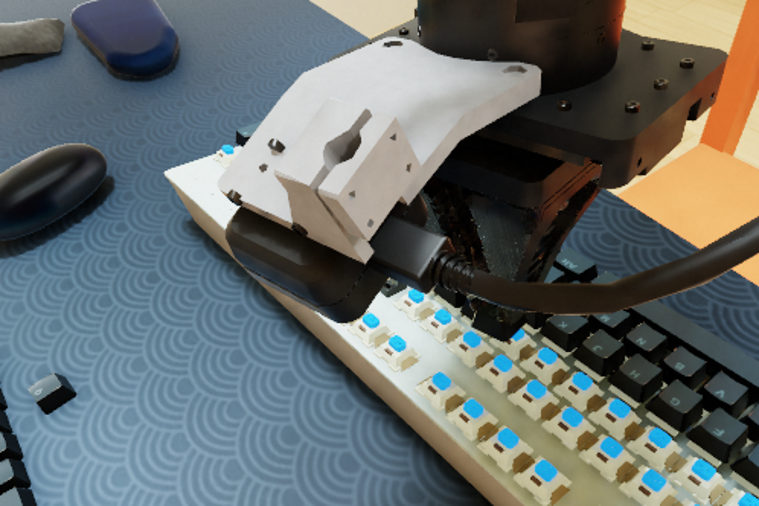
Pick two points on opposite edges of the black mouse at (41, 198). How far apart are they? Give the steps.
Real size ≈ 4.7 cm
Edges: (20, 161), (53, 220)
Size in the image = √((53 − 20)² + (220 − 161)²) = 68 px
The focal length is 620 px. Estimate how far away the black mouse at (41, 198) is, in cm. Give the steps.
Distance from the camera = focal length × real size / size in the image = 620 × 4.7 / 68 = 42.9 cm
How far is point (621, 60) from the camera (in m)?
0.18
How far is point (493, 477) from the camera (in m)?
0.24
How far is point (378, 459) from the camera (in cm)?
29.0
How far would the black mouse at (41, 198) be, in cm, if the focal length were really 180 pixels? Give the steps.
Distance from the camera = focal length × real size / size in the image = 180 × 4.7 / 68 = 12.4 cm
